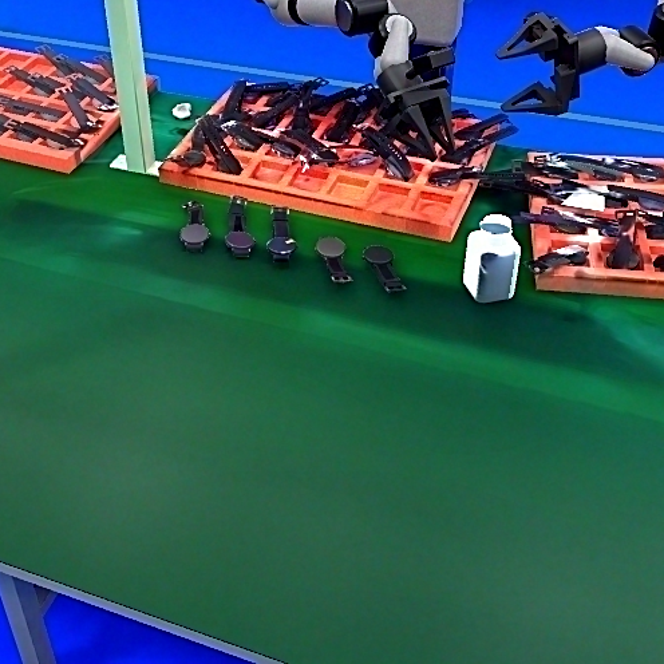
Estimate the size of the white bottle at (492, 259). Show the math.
True size: about 12.4 cm
Endpoints: (487, 302), (498, 214)
Size in pixels = sqrt((498 - 487)^2 + (302 - 214)^2) = 89 px
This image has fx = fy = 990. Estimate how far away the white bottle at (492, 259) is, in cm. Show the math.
Depth = focal length * true size / size in pixels = 990 * 12.4 / 89 = 137.9 cm
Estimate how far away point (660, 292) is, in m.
1.369
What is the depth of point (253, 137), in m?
1.702
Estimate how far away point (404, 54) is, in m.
1.388
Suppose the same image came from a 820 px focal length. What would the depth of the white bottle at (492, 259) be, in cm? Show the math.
Depth = focal length * true size / size in pixels = 820 * 12.4 / 89 = 114.2 cm
